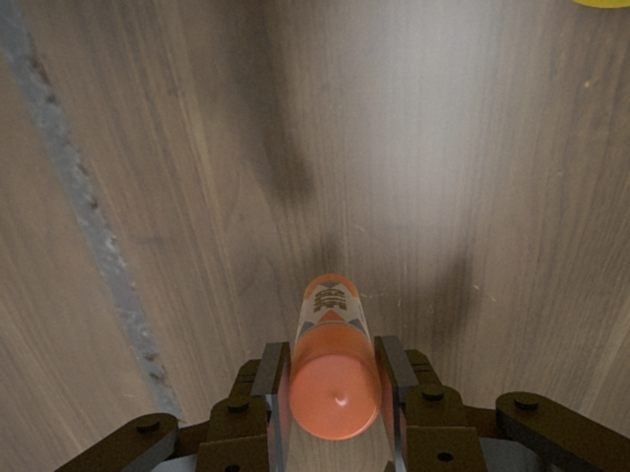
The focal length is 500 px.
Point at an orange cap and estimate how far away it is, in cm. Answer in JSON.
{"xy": [334, 391], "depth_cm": 14.0}
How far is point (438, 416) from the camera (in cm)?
10.2
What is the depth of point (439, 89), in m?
0.263
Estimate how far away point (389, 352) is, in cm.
13.8
